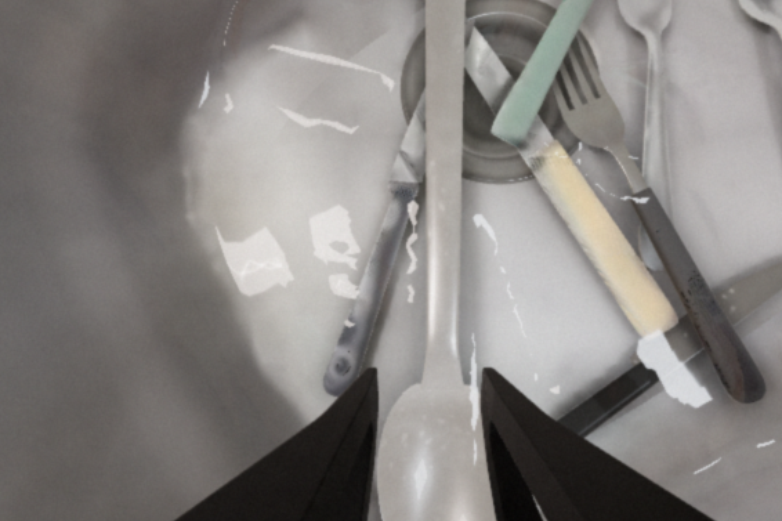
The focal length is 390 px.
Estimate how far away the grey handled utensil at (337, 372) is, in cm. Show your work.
Actual size: about 2.2 cm
Edges: (330, 395), (346, 348)
Size in pixels = sqrt((346 - 330)^2 + (395 - 348)^2) = 50 px
Depth = focal length * actual size / size in pixels = 390 * 2.2 / 50 = 17.2 cm
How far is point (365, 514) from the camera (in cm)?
9.3
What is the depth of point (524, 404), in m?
0.085
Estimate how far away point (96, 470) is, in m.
0.113
